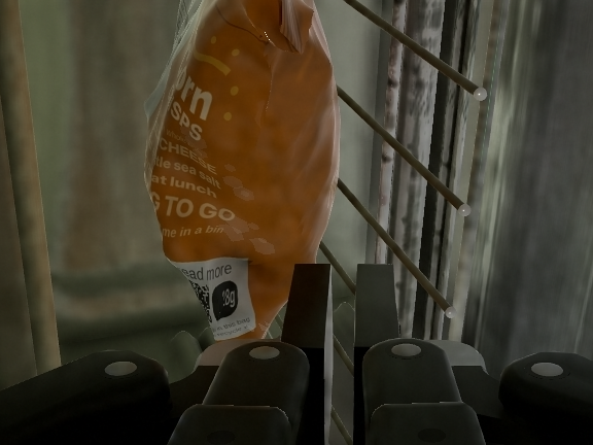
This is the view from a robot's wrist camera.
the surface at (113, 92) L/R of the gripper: Left
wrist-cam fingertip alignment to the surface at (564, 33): Right: 5.8 centimeters, then up: 4.3 centimeters
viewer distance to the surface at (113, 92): 37.1 centimeters
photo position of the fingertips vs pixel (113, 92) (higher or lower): Lower
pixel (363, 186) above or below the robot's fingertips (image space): Above
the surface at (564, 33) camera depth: 25.6 centimeters
